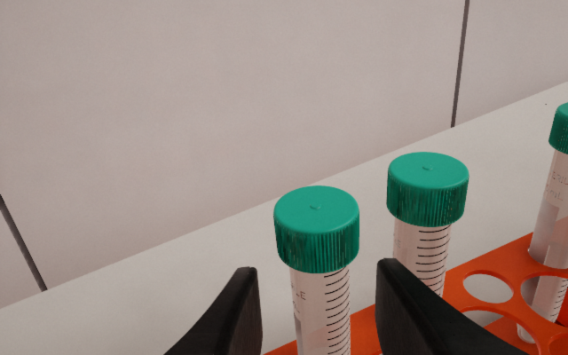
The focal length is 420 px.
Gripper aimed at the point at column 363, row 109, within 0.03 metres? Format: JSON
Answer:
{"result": false}
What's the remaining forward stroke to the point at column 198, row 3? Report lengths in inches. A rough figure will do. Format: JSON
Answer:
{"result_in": 8}
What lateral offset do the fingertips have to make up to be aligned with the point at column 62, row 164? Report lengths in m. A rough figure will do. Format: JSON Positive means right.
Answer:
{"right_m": -0.16}
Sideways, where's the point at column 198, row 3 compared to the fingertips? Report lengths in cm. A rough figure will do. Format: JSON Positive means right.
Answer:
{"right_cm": -7}
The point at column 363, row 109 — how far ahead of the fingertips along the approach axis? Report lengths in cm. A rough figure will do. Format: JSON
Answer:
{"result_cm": 28}
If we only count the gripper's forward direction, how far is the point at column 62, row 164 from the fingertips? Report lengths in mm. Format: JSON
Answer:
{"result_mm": 155}
